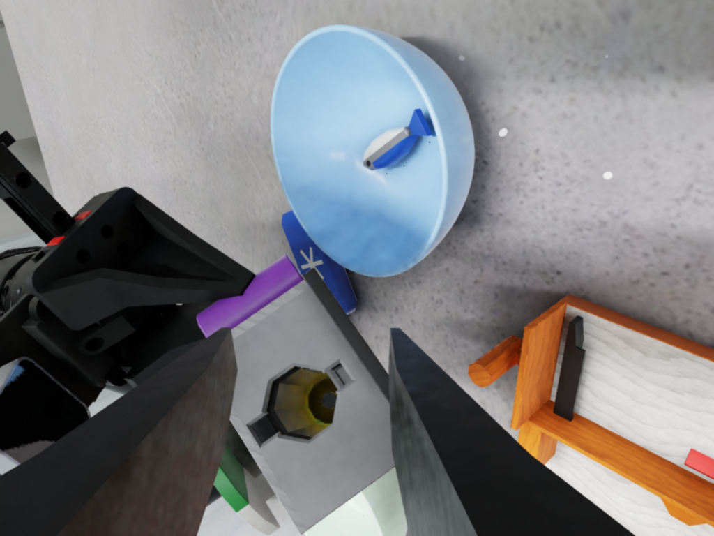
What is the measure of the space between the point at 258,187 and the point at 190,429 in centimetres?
40.4

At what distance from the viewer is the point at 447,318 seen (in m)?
0.367

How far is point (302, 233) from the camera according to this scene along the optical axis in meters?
0.425

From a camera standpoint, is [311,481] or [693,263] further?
[693,263]

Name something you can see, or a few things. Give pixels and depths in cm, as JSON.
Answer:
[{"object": "sardine", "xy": [401, 139], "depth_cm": 31.8}]

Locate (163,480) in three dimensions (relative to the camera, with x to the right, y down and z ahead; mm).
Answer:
(-24, 26, 72)

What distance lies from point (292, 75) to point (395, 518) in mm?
310

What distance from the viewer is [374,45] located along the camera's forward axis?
0.293m

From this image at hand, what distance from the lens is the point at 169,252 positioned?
0.253 meters

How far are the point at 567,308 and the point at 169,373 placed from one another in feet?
0.799

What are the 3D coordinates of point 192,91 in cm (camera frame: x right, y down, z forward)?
(-13.7, -14.6, 49.3)

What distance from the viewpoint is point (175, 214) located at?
0.598 m

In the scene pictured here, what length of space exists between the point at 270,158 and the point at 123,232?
0.202 meters

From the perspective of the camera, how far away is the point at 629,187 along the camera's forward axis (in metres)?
0.258

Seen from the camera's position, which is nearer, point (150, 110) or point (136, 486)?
point (136, 486)

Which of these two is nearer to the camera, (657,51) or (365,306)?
(657,51)

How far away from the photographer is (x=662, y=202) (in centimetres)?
25.0

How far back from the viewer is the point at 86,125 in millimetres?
689
